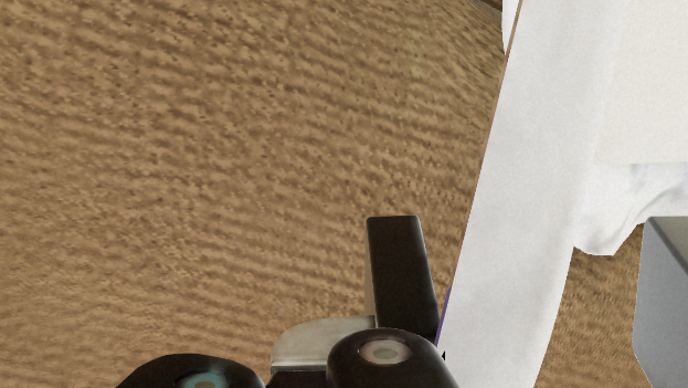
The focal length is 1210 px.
Where along the depth axis is the point at (x=606, y=329), counting from the camera?
Roughly 32.9cm.

Along the viewing direction, how far away is the point at (x=479, y=275)?
Roughly 13.5cm.

The point at (x=447, y=334) is how far from the camera?
Roughly 13.3cm.

